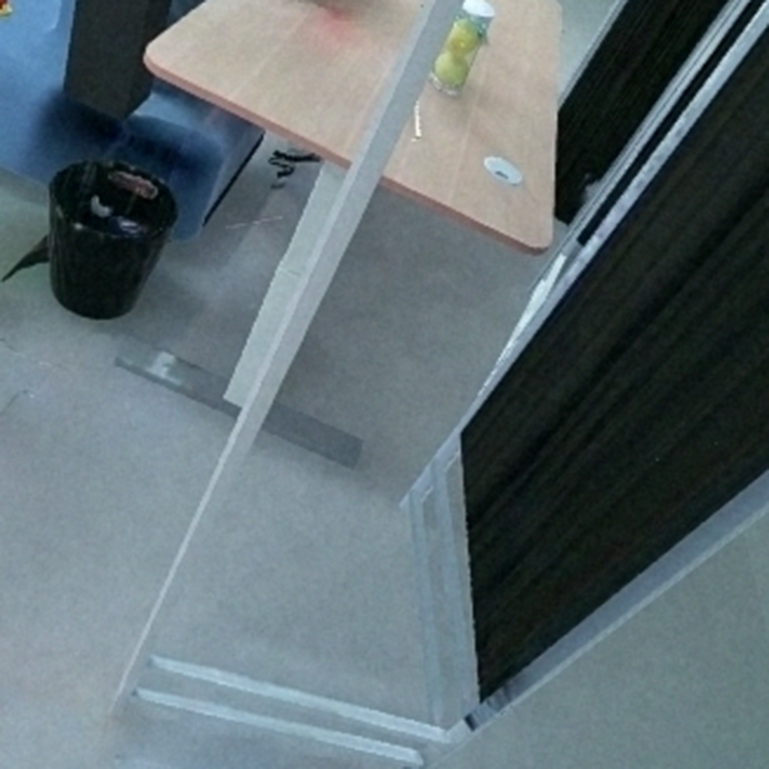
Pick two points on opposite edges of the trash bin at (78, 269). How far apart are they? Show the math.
True span ≈ 34.6 cm
Opposite edges: (112, 159), (112, 319)
Span in pixels = 319 - 159 = 160 px
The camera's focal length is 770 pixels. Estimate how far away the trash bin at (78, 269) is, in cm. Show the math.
Distance from the camera = focal length × true span / span in pixels = 770 × 34.6 / 160 = 166.5 cm
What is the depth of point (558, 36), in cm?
204.6
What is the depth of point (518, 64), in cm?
176.9
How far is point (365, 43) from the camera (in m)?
1.509
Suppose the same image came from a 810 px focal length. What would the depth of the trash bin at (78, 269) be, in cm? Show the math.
Distance from the camera = focal length × true span / span in pixels = 810 × 34.6 / 160 = 175.2 cm
